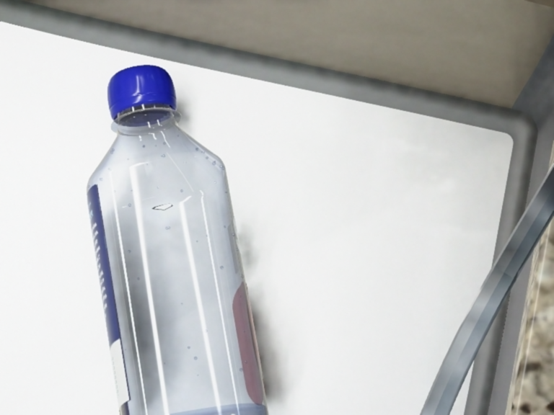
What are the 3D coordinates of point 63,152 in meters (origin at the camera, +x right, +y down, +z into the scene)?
(-0.102, -0.026, 0.998)

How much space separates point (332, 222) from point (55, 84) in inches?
5.90

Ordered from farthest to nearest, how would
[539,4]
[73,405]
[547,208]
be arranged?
1. [73,405]
2. [539,4]
3. [547,208]

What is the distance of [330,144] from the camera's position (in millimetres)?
1005

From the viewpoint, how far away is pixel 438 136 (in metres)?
1.008

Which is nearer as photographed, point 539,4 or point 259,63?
point 539,4

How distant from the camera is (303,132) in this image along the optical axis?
100.6 cm

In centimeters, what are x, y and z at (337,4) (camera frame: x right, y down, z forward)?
(2.7, -9.2, 94.0)

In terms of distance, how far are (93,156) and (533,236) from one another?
604 mm

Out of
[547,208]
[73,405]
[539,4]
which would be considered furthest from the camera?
[73,405]

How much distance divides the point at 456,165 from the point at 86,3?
0.194 m

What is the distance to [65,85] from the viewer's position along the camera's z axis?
1.007 metres

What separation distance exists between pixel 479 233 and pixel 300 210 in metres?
0.086

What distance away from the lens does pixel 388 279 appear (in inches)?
38.87

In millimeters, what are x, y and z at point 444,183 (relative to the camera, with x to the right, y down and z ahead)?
(81, -12, 1002)

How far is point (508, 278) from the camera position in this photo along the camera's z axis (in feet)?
1.351

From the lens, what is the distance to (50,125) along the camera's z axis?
1.001m

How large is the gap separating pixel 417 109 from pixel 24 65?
7.54 inches

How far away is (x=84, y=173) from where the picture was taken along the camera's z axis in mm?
996

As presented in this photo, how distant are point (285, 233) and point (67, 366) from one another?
121mm

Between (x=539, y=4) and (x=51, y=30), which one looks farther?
(x=51, y=30)

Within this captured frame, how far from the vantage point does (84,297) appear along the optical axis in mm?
980
